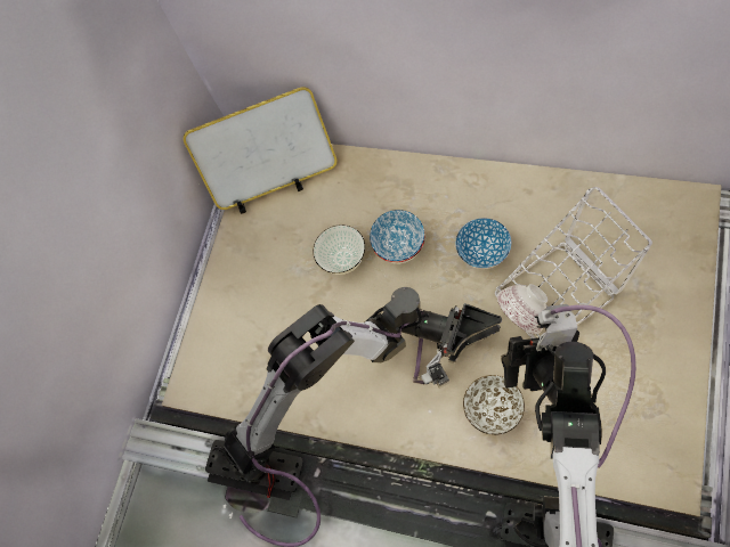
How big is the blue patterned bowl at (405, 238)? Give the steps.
Actual size: about 11.9 cm
Edges: (369, 235), (424, 235)
Size in the image = 424 - 369 = 55 px
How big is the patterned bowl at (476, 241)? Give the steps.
Actual size: about 11.7 cm
Edges: (464, 261), (501, 224)
Size in the image = sqrt((501 - 464)^2 + (261 - 224)^2) = 52 px
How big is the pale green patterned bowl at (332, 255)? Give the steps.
Actual size: about 11.8 cm
Edges: (327, 272), (350, 226)
Size in the image = sqrt((350 - 327)^2 + (272 - 226)^2) = 51 px
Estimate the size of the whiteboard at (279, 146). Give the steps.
Actual size: about 30.7 cm
Edges: (201, 177), (325, 129)
Size in the image = sqrt((325 - 201)^2 + (177 - 129)^2) = 133 px
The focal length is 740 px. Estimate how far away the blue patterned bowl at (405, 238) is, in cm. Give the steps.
Distance = focal length * actual size / size in the image = 740 * 11.9 / 55 = 160.1 cm
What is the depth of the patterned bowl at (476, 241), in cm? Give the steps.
Distance = focal length * actual size / size in the image = 740 * 11.7 / 52 = 166.5 cm
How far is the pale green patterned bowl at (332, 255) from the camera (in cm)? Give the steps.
Distance = focal length * actual size / size in the image = 740 * 11.8 / 51 = 171.2 cm
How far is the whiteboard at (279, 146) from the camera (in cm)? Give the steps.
Distance = focal length * actual size / size in the image = 740 * 30.7 / 133 = 170.8 cm
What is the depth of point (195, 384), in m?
1.63
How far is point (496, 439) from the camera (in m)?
1.49
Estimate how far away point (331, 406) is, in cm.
156.5
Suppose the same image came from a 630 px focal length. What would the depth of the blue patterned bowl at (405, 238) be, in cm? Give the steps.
Distance = focal length * actual size / size in the image = 630 * 11.9 / 55 = 136.3 cm
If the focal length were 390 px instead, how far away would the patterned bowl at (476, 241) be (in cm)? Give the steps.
Distance = focal length * actual size / size in the image = 390 * 11.7 / 52 = 87.8 cm
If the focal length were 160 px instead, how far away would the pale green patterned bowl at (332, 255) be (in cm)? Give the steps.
Distance = focal length * actual size / size in the image = 160 * 11.8 / 51 = 37.0 cm
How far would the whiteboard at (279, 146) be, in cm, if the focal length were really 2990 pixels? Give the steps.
Distance = focal length * actual size / size in the image = 2990 * 30.7 / 133 = 690.2 cm
